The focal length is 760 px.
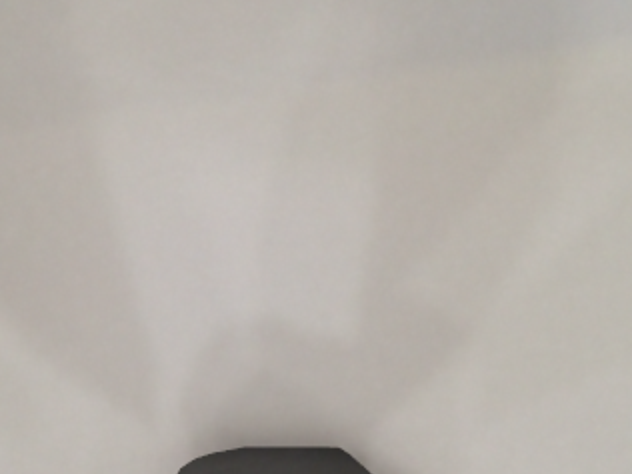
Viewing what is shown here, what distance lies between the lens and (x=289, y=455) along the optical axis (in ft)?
0.365

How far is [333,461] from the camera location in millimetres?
110

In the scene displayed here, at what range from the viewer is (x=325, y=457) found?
0.365ft

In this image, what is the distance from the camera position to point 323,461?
110 millimetres

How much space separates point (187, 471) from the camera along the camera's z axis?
0.345 feet

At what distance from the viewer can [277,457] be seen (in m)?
0.110
